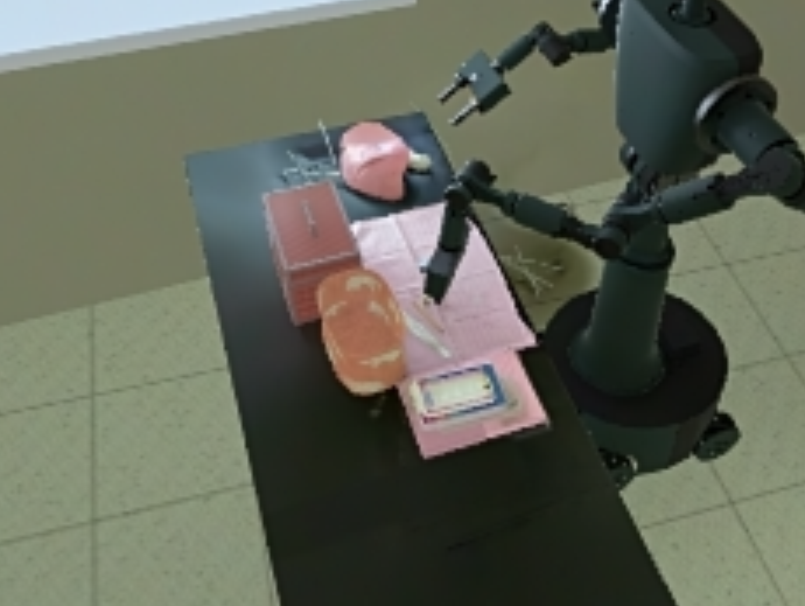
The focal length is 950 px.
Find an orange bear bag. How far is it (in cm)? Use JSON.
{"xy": [372, 306], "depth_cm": 191.5}
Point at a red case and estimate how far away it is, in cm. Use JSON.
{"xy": [313, 239], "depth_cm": 185.2}
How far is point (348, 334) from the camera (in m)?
1.88
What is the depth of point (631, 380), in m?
2.38
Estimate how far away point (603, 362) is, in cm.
237.1
